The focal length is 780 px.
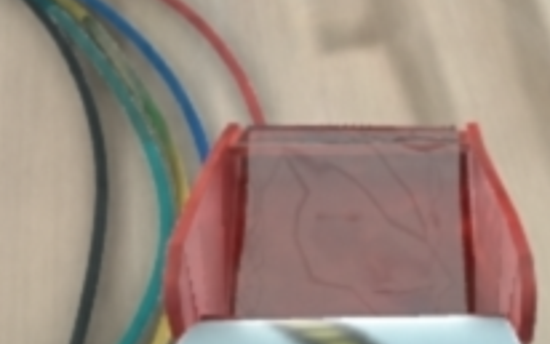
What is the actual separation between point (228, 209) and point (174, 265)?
0.167ft

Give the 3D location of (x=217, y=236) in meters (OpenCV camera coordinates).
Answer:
(-0.011, 0.013, 0.159)

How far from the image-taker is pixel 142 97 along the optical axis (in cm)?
29.5

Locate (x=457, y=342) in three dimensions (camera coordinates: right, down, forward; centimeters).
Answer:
(2.6, 2.4, 10.8)

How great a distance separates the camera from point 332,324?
0.394ft

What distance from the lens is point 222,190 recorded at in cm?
17.0

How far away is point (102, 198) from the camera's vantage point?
0.278 m

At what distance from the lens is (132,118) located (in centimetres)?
28.7

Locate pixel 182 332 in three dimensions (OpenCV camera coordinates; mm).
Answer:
(-14, 25, 125)

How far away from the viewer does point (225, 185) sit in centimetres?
17.2

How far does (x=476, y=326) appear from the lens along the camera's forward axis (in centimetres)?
11.3

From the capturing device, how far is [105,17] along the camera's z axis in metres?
0.316

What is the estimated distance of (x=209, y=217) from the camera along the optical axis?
152 millimetres
